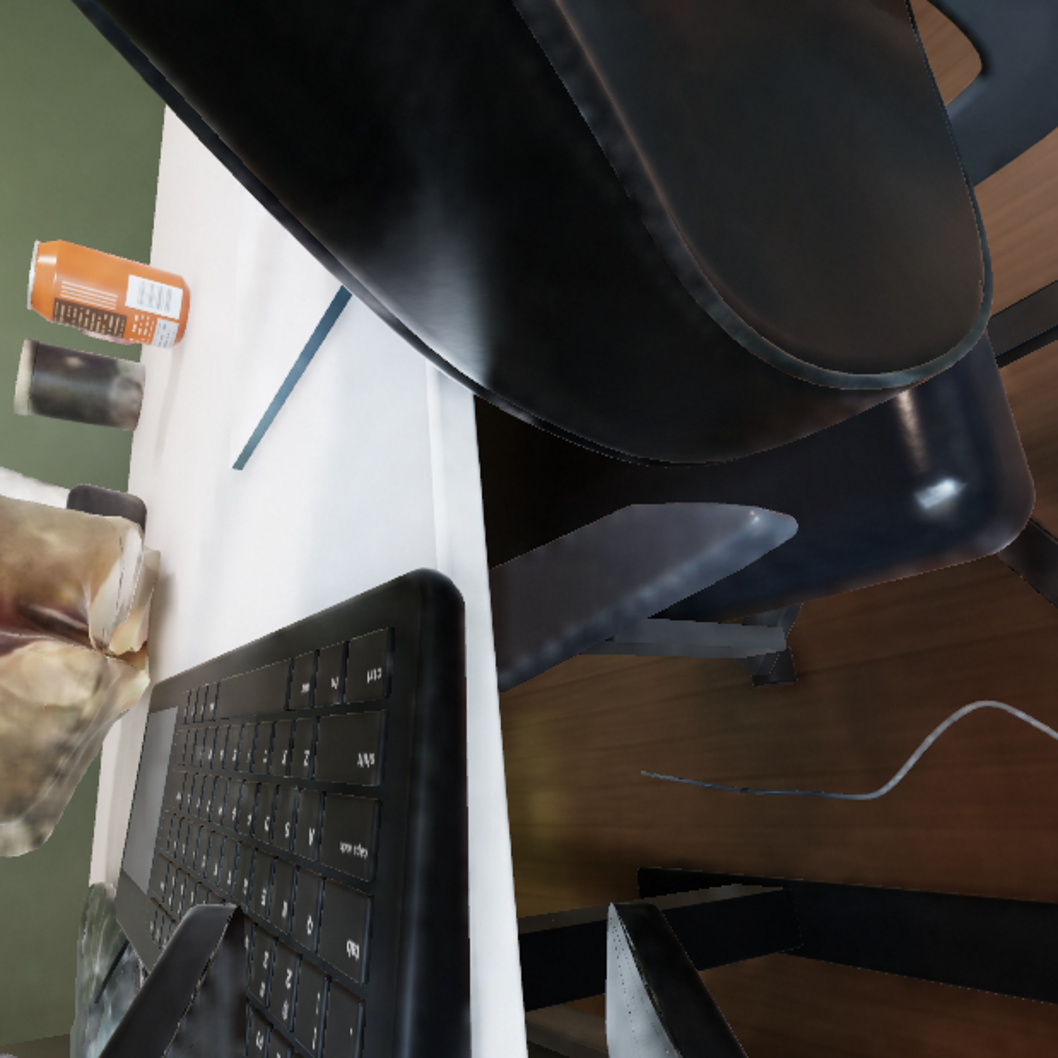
A gripper closing on the dark tin seen at (40, 376) needs an opening of about 8cm.
To grasp the drink can seen at (55, 270), the gripper must open about 6cm.
In the depth comparison of the dark tin seen at (40, 376) and the brown hollow container seen at (58, 693), the closer one is the brown hollow container.
The z-distance from the camera to the drink can seen at (55, 270) is 56cm.
